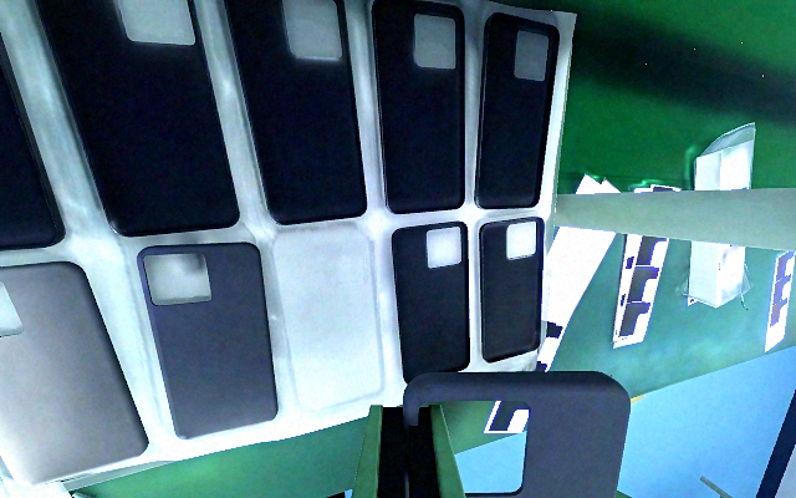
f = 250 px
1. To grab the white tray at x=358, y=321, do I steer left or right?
left
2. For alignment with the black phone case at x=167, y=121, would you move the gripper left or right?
left
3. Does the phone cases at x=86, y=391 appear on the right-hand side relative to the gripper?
no
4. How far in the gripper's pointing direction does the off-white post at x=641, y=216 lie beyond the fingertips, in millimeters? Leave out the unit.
176
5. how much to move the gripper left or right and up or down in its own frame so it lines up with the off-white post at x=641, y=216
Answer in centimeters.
right: 23 / up: 4
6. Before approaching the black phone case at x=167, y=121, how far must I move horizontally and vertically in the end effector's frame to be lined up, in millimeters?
left: 166 / up: 117
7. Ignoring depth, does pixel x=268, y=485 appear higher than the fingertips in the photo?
no
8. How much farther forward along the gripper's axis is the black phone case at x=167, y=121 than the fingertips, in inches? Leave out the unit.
5
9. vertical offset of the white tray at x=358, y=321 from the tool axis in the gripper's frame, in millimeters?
down: 57
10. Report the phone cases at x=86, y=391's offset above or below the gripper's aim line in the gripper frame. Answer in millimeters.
down: 70
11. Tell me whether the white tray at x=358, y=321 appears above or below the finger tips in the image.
above
